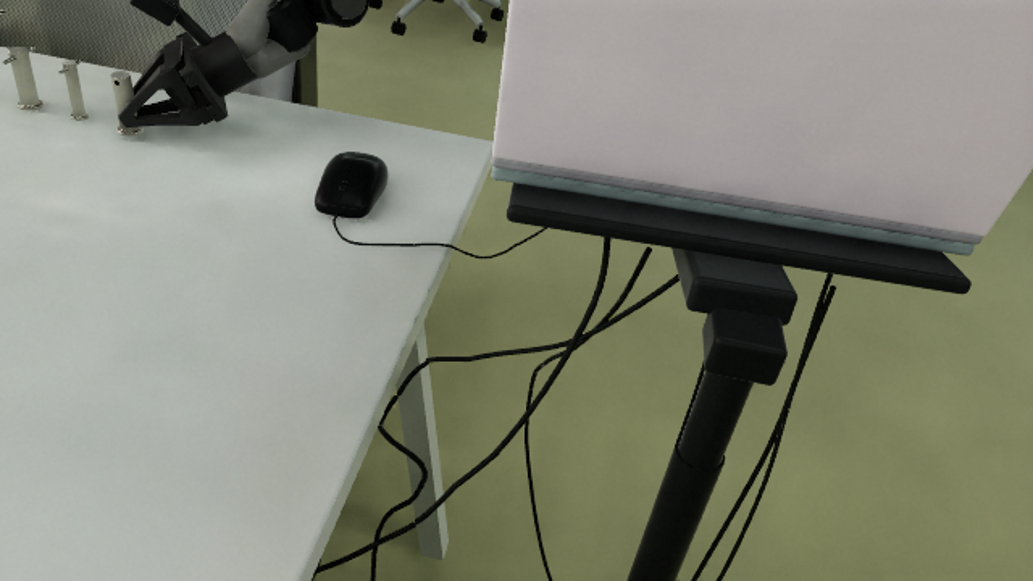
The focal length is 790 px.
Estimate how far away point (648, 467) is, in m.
1.57
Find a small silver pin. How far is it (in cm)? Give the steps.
Location: (71, 73)
Edges: (70, 59), (80, 120)
Apparent size = √((80 − 70)² + (120 − 59)²) = 62 px
Actual size ≈ 6.6 cm
Depth = focal length × actual size / apparent size = 790 × 6.6 / 62 = 84.1 cm
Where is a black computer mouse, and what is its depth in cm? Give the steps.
Location: (368, 175)
Edges: (322, 175), (380, 195)
Apparent size = √((380 − 322)² + (195 − 175)²) = 61 px
Actual size ≈ 6.0 cm
Depth = focal length × actual size / apparent size = 790 × 6.0 / 61 = 77.7 cm
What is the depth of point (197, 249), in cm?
70.6
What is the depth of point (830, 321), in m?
2.07
